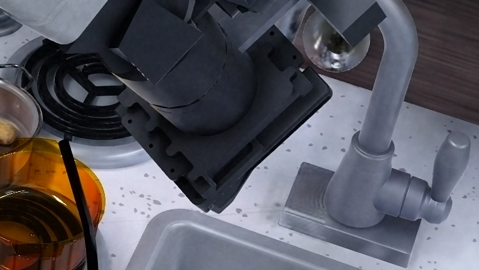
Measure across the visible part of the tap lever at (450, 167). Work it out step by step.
True size ~ 2.1 cm
Endpoints: (434, 159), (463, 174)
Apparent size = sqrt((463 - 434)**2 + (174 - 159)**2) = 33 px
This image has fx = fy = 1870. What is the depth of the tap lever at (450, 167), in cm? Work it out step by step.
Distance = focal length * true size / apparent size = 1870 * 2.1 / 33 = 119.0 cm
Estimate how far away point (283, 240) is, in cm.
125.3
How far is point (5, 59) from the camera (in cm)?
133.4
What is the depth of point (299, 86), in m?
1.027
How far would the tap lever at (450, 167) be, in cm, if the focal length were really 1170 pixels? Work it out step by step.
Distance = focal length * true size / apparent size = 1170 * 2.1 / 33 = 74.5 cm
